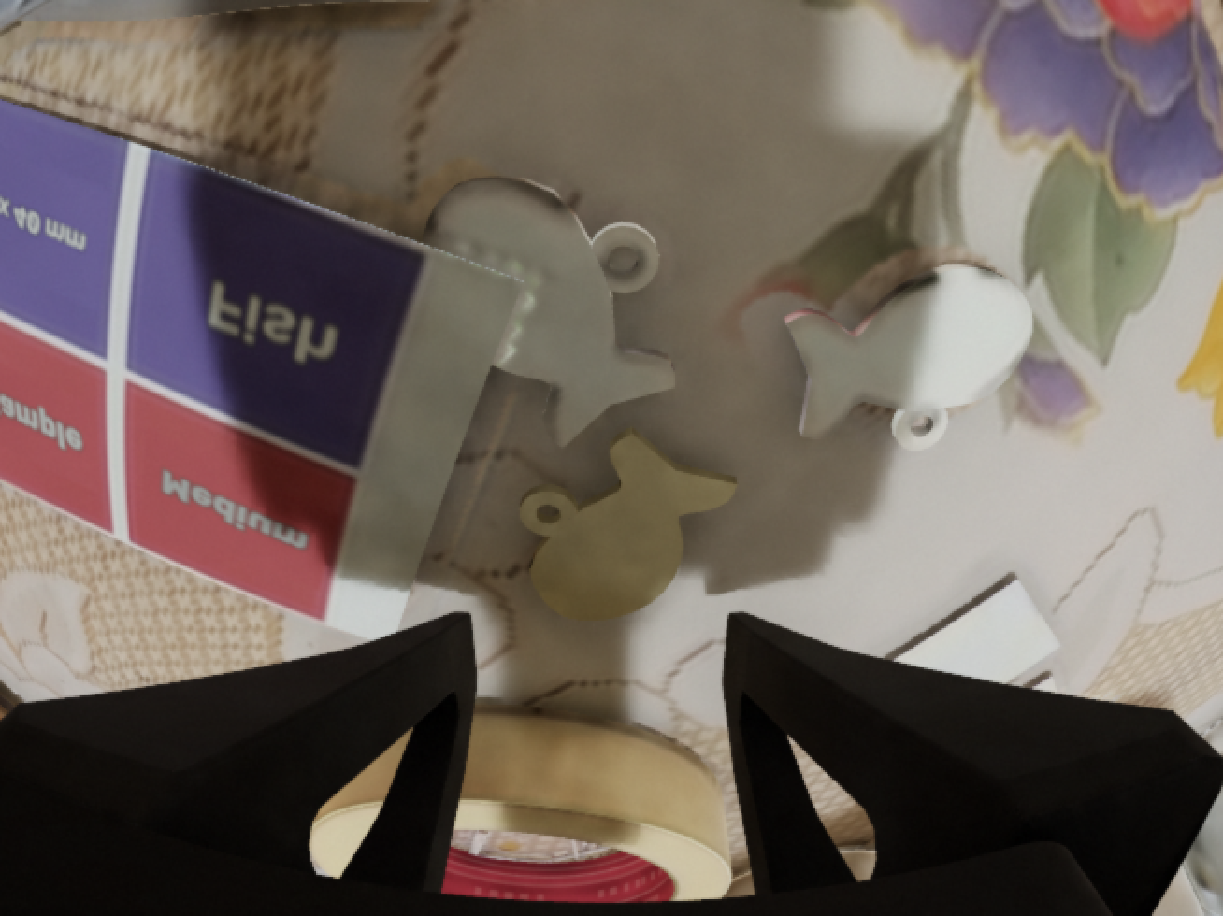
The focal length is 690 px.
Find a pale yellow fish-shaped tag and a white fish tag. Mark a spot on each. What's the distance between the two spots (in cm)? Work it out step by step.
Pale yellow fish-shaped tag: at (575, 565), depth ≈ 11.4 cm
White fish tag: at (552, 324), depth ≈ 9.3 cm
Gap in the image plane ≈ 3.9 cm
Depth gap = 11.4 - 9.3 = 2.1 cm
Straight-line distance = √(gap in the image plane² + depth gap²) = √(3.9² + 2.1²) = 4.4 cm
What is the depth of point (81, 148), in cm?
7.9
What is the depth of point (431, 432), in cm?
10.2
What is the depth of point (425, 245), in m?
0.087
